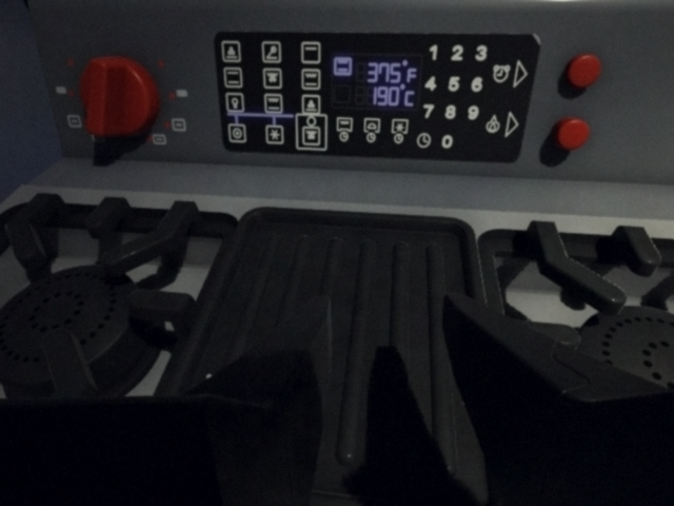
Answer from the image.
nearer the camera, the spot at pixel column 352, row 375 or the spot at pixel column 439, row 207: the spot at pixel column 352, row 375
far object the spot at pixel column 571, row 350 vs the spot at pixel column 96, row 32: the spot at pixel column 96, row 32
true distance the spot at pixel column 571, row 350 to the spot at pixel column 526, row 416: 0.014 m
the spot at pixel column 310, row 245 distance to camera: 0.179 m
sensor-to-spot at pixel column 472, row 32 distance: 0.195 m
